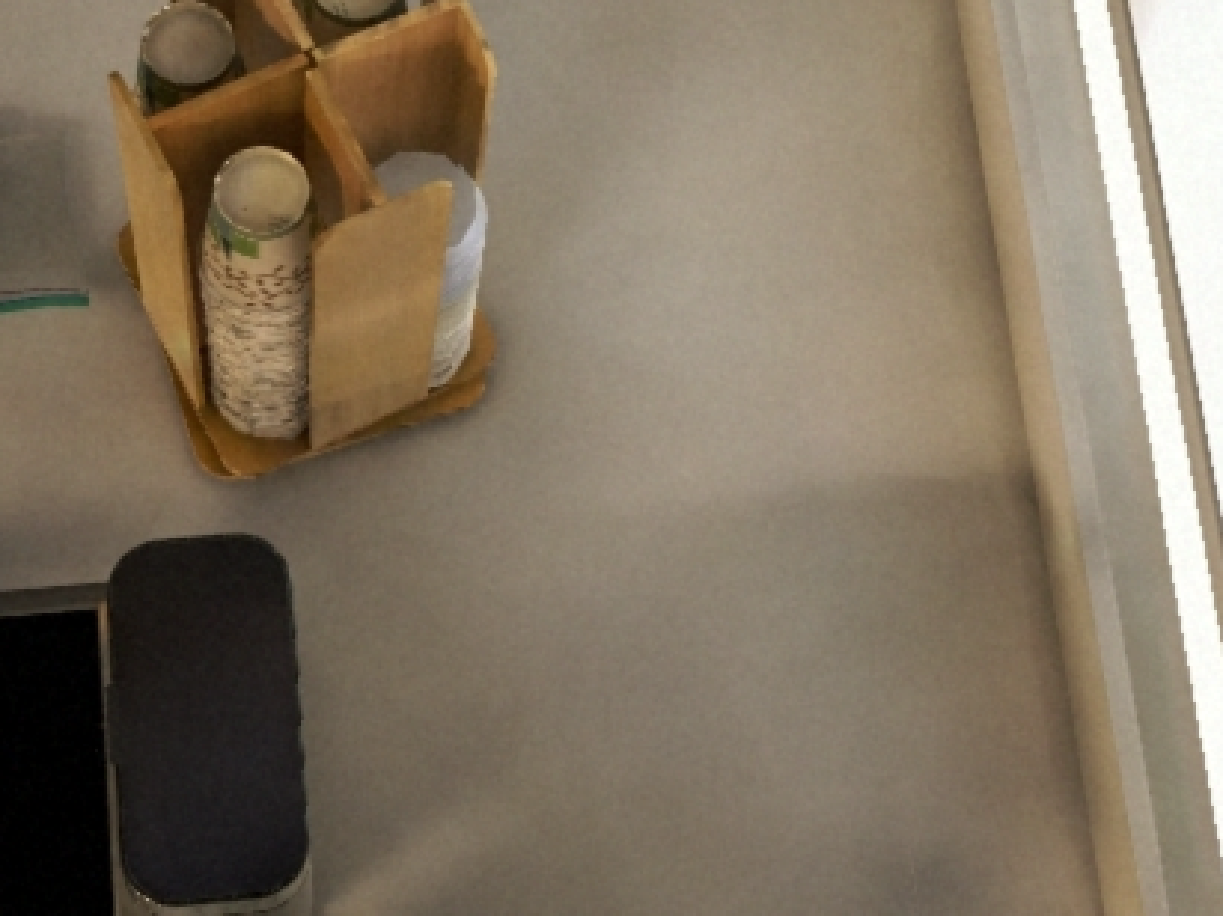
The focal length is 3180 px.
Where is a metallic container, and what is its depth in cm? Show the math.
Location: (218, 774)
Edges: (107, 735), (303, 721)
Apparent span = sqrt((303 - 107)^2 + (735 - 721)^2) = 196 px
Real span ≈ 12.5 cm
Depth = focal length * real span / apparent span = 3180 * 12.5 / 196 = 202.8 cm
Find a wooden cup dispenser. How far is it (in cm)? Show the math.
Location: (382, 132)
Edges: (125, 193), (481, 174)
Apparent span = sqrt((481 - 125)^2 + (193 - 174)^2) = 357 px
Real span ≈ 24.1 cm
Depth = focal length * real span / apparent span = 3180 * 24.1 / 357 = 214.7 cm
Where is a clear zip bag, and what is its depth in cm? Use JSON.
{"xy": [7, 206], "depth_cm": 238.4}
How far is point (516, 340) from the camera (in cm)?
241.7
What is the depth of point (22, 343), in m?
2.368
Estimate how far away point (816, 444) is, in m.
2.417
